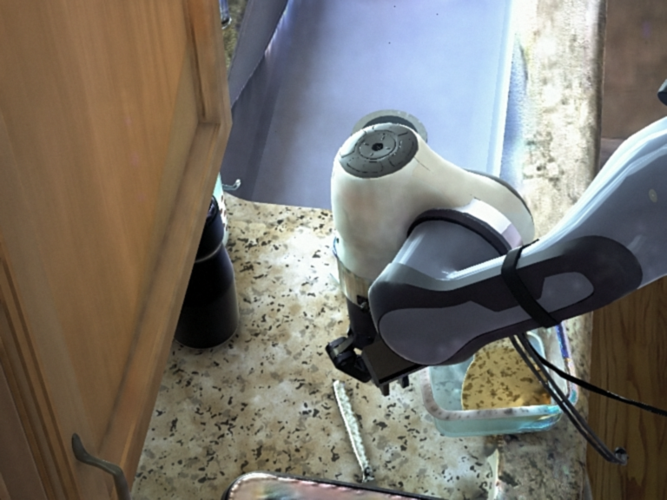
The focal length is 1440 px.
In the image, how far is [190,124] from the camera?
106.2 cm

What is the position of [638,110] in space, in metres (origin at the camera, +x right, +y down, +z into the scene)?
(0.589, -0.269, 2.784)

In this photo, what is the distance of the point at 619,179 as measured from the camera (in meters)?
1.051

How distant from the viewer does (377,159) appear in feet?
3.971

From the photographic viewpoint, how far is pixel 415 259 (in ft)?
3.871

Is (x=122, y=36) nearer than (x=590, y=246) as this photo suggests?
Yes

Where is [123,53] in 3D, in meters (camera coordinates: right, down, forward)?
(-0.126, -0.118, 0.864)

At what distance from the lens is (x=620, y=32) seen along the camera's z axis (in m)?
2.643

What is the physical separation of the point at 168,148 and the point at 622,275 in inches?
13.44

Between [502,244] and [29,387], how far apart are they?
562 mm

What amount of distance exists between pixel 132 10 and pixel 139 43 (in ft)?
0.095

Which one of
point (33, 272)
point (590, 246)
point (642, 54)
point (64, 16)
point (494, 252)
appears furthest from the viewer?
point (642, 54)

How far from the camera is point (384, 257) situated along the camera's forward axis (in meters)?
1.271

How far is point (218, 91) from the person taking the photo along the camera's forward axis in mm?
1079

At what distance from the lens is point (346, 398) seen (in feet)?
5.214

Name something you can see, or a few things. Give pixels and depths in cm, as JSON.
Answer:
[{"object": "table knife", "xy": [358, 446], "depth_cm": 154.9}]

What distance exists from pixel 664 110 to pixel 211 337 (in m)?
1.434

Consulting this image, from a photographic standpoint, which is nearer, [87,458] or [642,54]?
[87,458]
